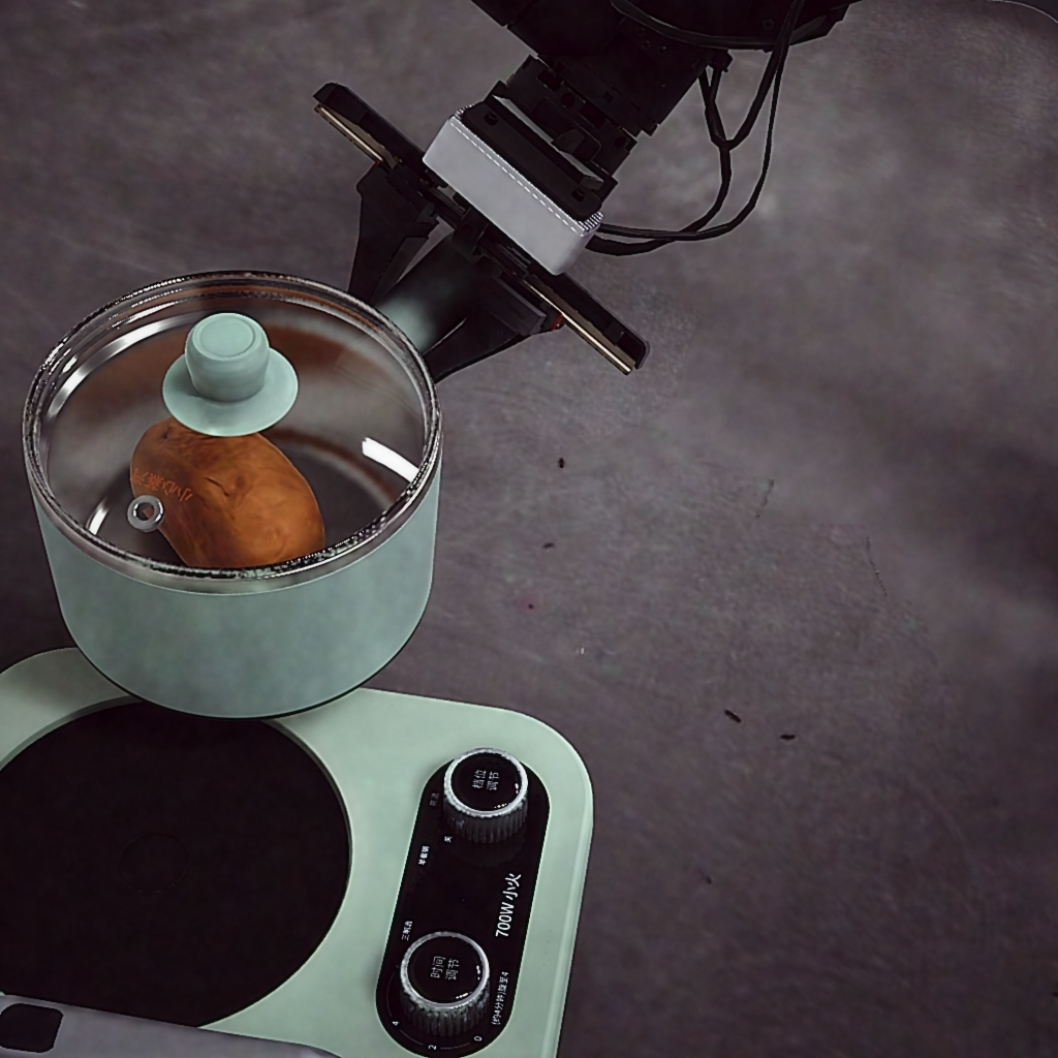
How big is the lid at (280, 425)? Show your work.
True size ≈ 15.5 cm
Opposite edges: (22, 425), (437, 425)
Size in pixels = 437 - 22 = 415 px
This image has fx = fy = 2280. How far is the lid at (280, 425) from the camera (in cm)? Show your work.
Depth = focal length * true size / size in pixels = 2280 * 15.5 / 415 = 85.2 cm
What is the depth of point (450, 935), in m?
0.85
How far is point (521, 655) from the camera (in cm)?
102.8
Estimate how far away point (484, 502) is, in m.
1.09
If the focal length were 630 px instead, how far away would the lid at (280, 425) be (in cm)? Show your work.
Depth = focal length * true size / size in pixels = 630 * 15.5 / 415 = 23.5 cm
